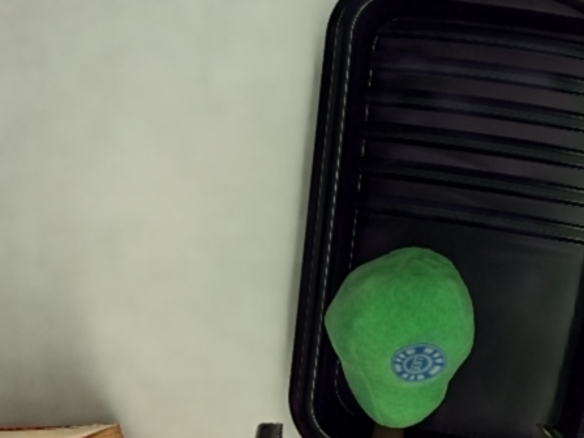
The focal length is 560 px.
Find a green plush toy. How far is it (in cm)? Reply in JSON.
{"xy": [407, 306], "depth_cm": 21.1}
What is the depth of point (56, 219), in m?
0.331
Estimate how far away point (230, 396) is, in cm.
31.4
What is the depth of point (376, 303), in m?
0.215
